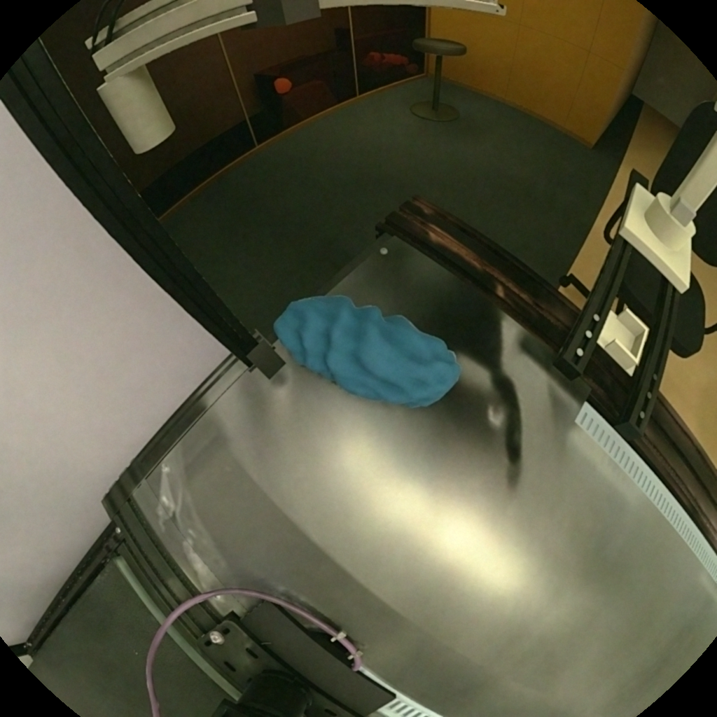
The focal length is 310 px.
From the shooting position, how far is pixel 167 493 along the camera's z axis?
0.287m

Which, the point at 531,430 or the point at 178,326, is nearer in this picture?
the point at 178,326

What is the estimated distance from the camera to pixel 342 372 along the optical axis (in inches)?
10.31

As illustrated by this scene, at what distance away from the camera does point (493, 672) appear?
7.46 inches

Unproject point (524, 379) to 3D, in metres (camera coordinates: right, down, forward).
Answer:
(0.179, 0.022, 0.304)

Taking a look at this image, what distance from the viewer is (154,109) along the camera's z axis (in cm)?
8.6

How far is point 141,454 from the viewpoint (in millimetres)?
305

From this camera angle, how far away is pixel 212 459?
0.299m

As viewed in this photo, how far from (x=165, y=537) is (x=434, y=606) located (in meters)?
0.298

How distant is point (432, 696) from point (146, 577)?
374mm

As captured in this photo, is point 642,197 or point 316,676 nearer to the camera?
point 316,676

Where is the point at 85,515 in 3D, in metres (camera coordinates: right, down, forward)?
(-0.374, 0.216, 0.273)

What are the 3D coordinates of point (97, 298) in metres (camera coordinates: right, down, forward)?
(-0.192, -0.044, 0.171)

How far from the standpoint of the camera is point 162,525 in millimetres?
273

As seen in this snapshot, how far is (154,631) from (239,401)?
33.6 centimetres

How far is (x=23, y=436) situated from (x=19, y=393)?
2.10 inches

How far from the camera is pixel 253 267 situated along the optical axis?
4.565 feet

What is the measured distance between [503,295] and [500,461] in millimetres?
193

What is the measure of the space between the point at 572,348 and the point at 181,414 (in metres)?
0.446

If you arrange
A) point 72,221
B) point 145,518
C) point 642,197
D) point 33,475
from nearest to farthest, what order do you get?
point 72,221 → point 33,475 → point 145,518 → point 642,197

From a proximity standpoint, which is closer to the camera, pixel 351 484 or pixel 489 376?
pixel 351 484

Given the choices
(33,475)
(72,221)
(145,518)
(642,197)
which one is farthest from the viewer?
(642,197)

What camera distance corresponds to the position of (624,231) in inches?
12.91
